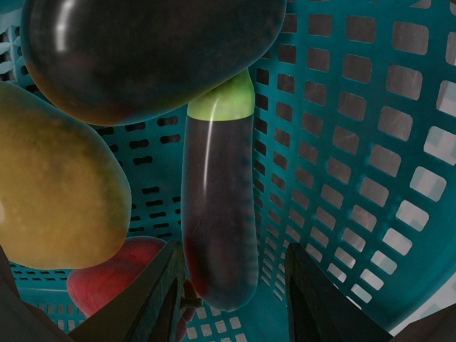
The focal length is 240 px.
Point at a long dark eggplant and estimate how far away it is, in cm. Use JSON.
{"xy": [208, 189], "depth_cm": 8.7}
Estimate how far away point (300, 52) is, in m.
0.07
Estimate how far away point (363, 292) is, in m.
0.28
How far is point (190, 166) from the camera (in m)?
0.09
